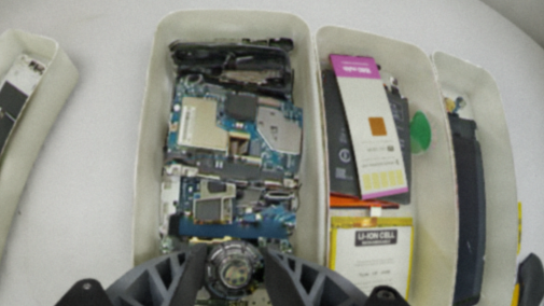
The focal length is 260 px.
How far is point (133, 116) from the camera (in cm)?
15.9
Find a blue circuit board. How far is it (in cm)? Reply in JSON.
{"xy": [268, 126], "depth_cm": 13.6}
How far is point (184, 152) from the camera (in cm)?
12.8
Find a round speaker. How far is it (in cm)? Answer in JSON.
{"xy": [240, 278], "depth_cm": 10.7}
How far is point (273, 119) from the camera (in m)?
0.137
